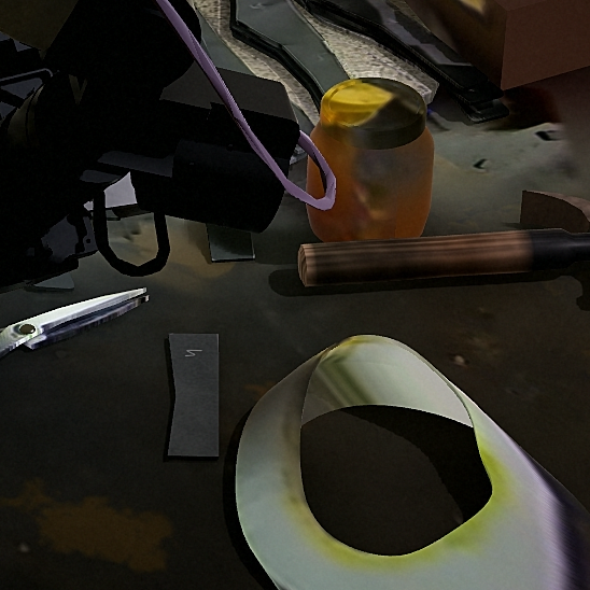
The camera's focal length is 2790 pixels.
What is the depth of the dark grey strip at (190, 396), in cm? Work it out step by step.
Actual span ≈ 2.4 cm
Opposite edges: (175, 396), (218, 396)
Span in pixels = 218 - 175 = 43 px
Depth = focal length * actual span / span in pixels = 2790 * 2.4 / 43 = 155.7 cm
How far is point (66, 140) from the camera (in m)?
1.288
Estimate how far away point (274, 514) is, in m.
1.471
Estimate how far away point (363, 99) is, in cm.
165.8
